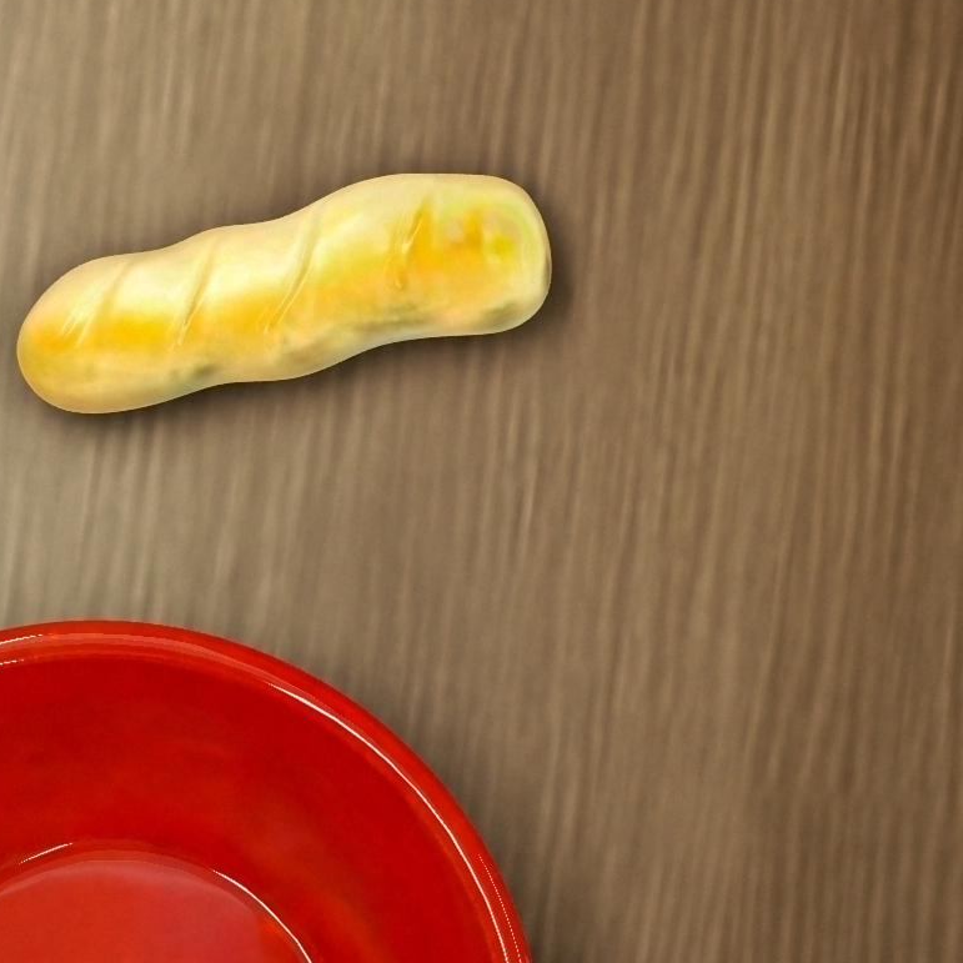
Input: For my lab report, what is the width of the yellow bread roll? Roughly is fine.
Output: 3 cm
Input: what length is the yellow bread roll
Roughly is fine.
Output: 10 cm
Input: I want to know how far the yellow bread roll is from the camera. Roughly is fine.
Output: 116 cm
